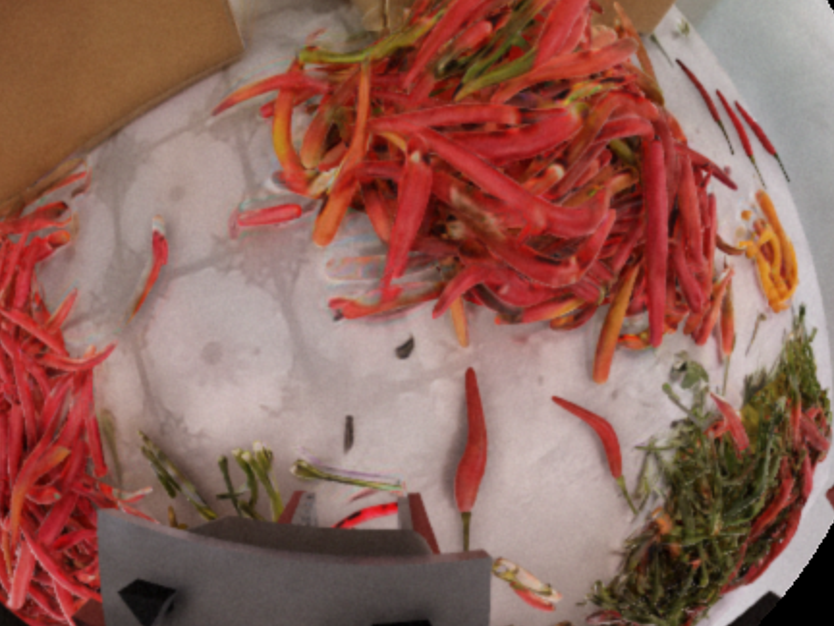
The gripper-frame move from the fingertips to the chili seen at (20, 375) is 190 mm left, 21 mm up and 25 mm forward.
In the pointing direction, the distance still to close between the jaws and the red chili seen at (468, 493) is 34 mm.
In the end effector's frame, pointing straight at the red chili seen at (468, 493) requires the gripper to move down.
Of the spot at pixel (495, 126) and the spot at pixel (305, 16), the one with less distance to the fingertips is the spot at pixel (495, 126).
